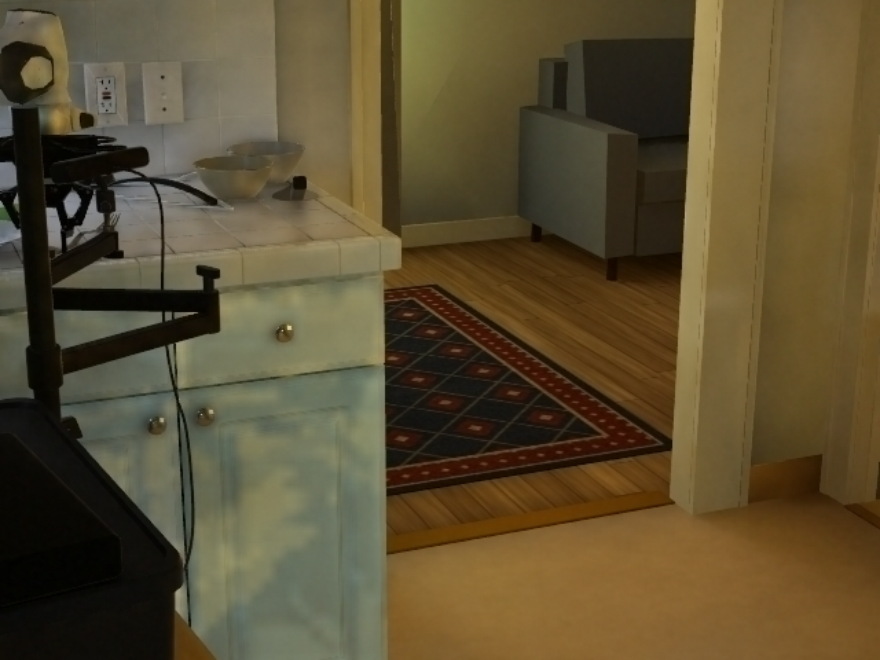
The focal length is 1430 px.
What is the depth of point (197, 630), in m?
2.357
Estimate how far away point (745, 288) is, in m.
3.336
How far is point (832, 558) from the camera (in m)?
3.241
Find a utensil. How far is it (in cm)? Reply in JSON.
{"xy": [288, 194], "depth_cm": 259.9}
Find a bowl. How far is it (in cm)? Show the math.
Pixel: (235, 182)
Edge pixels: (198, 177), (269, 177)
Size in pixels = 269 - 198 = 71 px
Actual size ≈ 12.6 cm
Distance from the camera = focal length · actual size / size in pixels = 1430 · 12.6 / 71 = 253.8 cm
